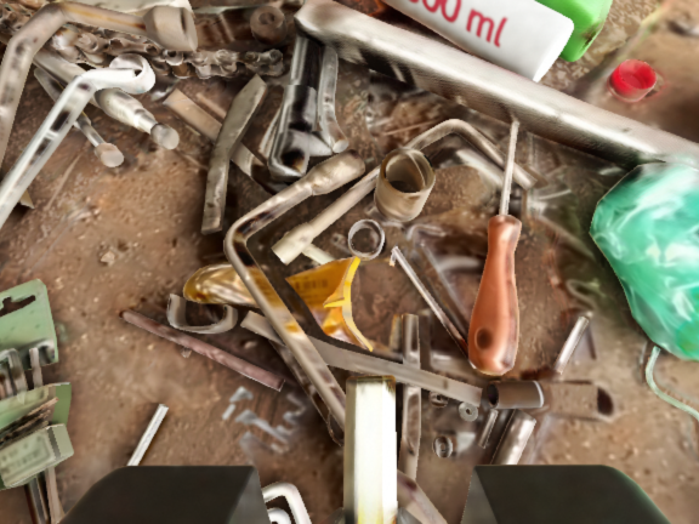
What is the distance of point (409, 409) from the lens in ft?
0.699

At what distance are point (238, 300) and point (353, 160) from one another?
126 mm

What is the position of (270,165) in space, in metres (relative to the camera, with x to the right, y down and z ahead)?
(-0.054, -0.067, 0.244)

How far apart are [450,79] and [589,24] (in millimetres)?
128

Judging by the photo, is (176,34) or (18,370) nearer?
(18,370)

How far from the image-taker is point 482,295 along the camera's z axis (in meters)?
0.217

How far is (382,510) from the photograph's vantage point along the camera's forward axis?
12.1cm

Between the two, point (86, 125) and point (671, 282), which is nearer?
point (671, 282)

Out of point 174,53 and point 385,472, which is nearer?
point 385,472

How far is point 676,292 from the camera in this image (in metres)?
0.211

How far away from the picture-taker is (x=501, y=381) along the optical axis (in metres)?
0.217

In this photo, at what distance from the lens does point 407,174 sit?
0.255m

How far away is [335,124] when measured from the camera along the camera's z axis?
25.4 centimetres

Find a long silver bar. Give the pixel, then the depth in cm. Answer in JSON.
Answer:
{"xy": [601, 132], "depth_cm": 25.5}

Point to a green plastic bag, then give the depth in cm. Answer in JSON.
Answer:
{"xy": [693, 265], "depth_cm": 20.8}

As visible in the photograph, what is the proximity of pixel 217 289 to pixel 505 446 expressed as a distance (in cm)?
20.9

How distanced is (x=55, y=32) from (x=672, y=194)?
456 millimetres

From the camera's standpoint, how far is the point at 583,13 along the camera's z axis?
0.266 metres

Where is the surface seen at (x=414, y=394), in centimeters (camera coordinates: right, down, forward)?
(4.2, 8.4, 21.5)
